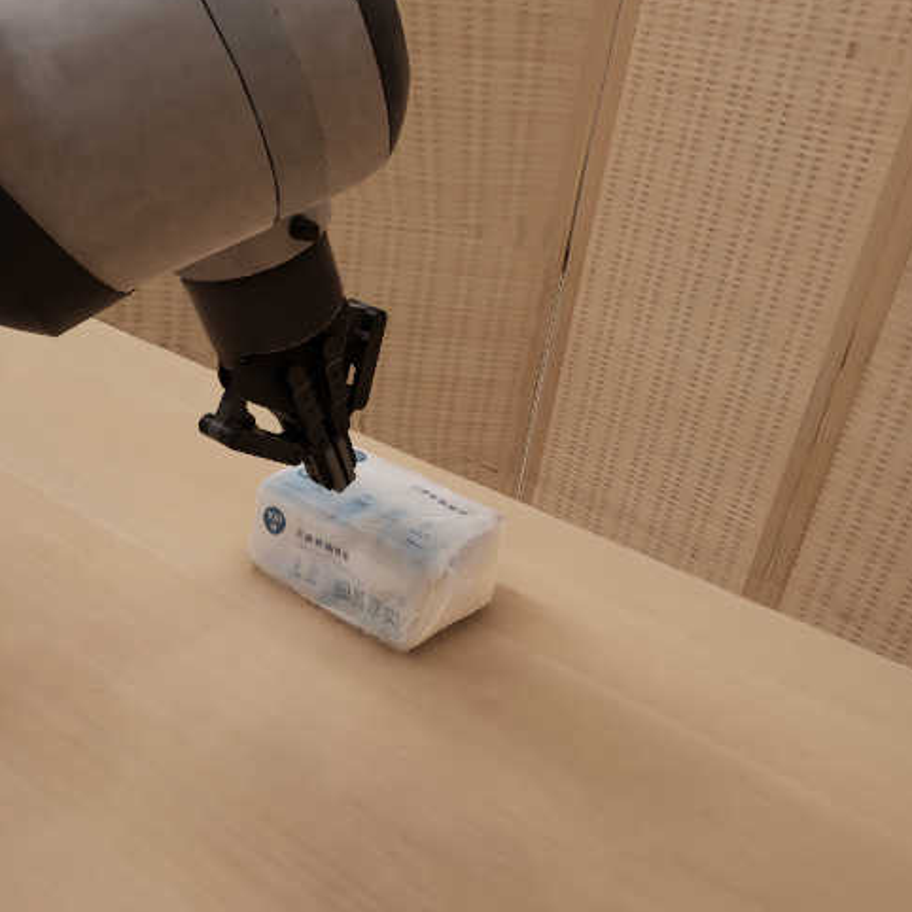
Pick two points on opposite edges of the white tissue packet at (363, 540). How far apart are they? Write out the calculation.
Real span ≈ 16.9 cm
Opposite edges: (257, 489), (489, 600)
Apparent span = sqrt((489 - 257)^2 + (600 - 489)^2) = 257 px
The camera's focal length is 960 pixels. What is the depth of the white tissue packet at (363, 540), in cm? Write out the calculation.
Depth = focal length * real span / apparent span = 960 * 16.9 / 257 = 63.1 cm
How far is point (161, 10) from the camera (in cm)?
28.2
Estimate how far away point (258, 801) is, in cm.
48.1
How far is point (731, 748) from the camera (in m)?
0.566
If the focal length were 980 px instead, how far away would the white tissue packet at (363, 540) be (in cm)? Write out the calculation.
Depth = focal length * real span / apparent span = 980 * 16.9 / 257 = 64.4 cm
